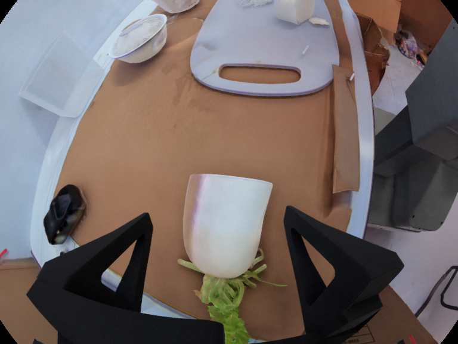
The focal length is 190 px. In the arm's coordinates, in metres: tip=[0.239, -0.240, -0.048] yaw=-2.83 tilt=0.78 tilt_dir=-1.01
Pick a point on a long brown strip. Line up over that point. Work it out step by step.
Long brown strip: at (350, 152)
Spot straight below the gripper: (231, 218)
Offset right in the image ≈ 0.115 m
Offset up in the image ≈ 0.049 m
Image right, in the arm's axes = (cos(yaw), sin(yaw)) = (cos(-2.83), sin(-2.83)) = (-0.952, -0.307)
Image up, in the arm's axes = (-sin(yaw), cos(yaw)) = (0.307, -0.952)
Move = offset right × image right + offset up × image up = 0.115 × (-0.952, -0.307) + 0.049 × (0.307, -0.952) = (-0.094, -0.082) m
Target = tip + move = (0.239, -0.240) + (-0.094, -0.082) = (0.145, -0.322) m
Length of the move = √((-0.094)² + (-0.082)²) = 0.125 m
Lined up before moving (within 0.02 m)? 0.125 ≥ 0.02, so no
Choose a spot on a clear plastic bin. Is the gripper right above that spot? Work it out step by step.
Clear plastic bin: at (62, 86)
Spot straight below the gripper: (231, 218)
Offset right in the image ≈ -0.284 m
Offset up in the image ≈ 0.209 m
Image right, in the arm's axes = (cos(yaw), sin(yaw)) = (cos(-2.83), sin(-2.83)) = (-0.952, -0.307)
Image up, in the arm's axes = (-sin(yaw), cos(yaw)) = (0.307, -0.952)
Move = offset right × image right + offset up × image up = -0.284 × (-0.952, -0.307) + 0.209 × (0.307, -0.952) = (0.335, -0.112) m
Target = tip + move = (0.239, -0.240) + (0.335, -0.112) = (0.574, -0.352) m
Length of the move = √(0.335² + (-0.112)²) = 0.353 m
Lined up (within 0.02 m)? 0.353 ≥ 0.02, so no
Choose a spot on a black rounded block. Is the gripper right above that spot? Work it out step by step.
Black rounded block: at (68, 205)
Spot straight below the gripper: (231, 218)
Offset right in the image ≈ -0.221 m
Offset up in the image ≈ 0.008 m
Image right, in the arm's axes = (cos(yaw), sin(yaw)) = (cos(-2.83), sin(-2.83)) = (-0.952, -0.307)
Image up, in the arm's axes = (-sin(yaw), cos(yaw)) = (0.307, -0.952)
Move = offset right × image right + offset up × image up = -0.221 × (-0.952, -0.307) + 0.008 × (0.307, -0.952) = (0.213, 0.060) m
Target = tip + move = (0.239, -0.240) + (0.213, 0.060) = (0.452, -0.180) m
Length of the move = √(0.213² + 0.060²) = 0.221 m
Lined up (within 0.02 m)? 0.221 ≥ 0.02, so no
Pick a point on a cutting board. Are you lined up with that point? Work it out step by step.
Cutting board: at (265, 40)
Spot straight below the gripper: (231, 218)
Offset right in the image ≈ 0.055 m
Offset up in the image ≈ 0.223 m
Image right, in the arm's axes = (cos(yaw), sin(yaw)) = (cos(-2.83), sin(-2.83)) = (-0.952, -0.307)
Image up, in the arm's axes = (-sin(yaw), cos(yaw)) = (0.307, -0.952)
Move = offset right × image right + offset up × image up = 0.055 × (-0.952, -0.307) + 0.223 × (0.307, -0.952) = (0.016, -0.229) m
Target = tip + move = (0.239, -0.240) + (0.016, -0.229) = (0.255, -0.469) m
Length of the move = √(0.016² + (-0.229)²) = 0.230 m
Lined up (within 0.02 m)? 0.230 ≥ 0.02, so no
